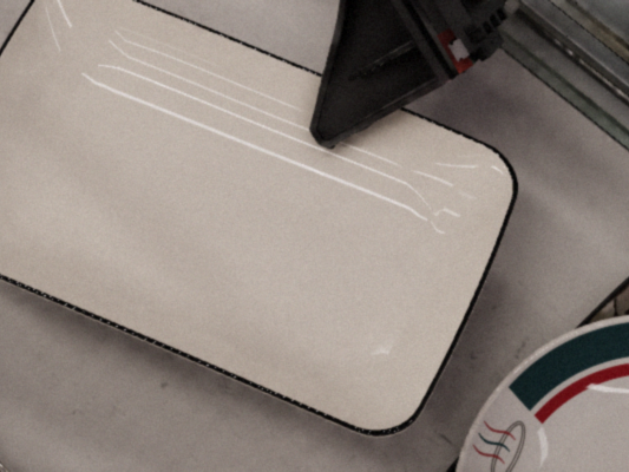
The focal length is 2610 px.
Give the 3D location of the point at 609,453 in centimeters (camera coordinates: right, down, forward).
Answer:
(14.5, 10.7, 128.5)

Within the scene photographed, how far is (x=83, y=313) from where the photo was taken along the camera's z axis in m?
1.199

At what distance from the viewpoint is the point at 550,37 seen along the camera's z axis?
1.375 metres

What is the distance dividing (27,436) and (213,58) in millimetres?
211

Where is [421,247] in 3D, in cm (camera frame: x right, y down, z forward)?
(5.1, 0.5, 123.8)

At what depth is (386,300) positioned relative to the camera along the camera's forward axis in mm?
1229

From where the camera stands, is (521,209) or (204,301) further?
(521,209)

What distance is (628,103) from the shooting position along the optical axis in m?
1.369

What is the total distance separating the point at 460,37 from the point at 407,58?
4.3 centimetres

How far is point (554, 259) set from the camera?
132.3 centimetres

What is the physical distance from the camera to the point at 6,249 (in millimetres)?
1227

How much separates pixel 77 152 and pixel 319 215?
0.120m

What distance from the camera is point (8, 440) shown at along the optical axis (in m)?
1.298

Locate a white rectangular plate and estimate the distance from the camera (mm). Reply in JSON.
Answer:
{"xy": [211, 142], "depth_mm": 1257}

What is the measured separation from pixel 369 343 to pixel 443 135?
10.6 cm

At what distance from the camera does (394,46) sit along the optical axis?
1227 millimetres

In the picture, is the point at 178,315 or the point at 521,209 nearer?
the point at 178,315
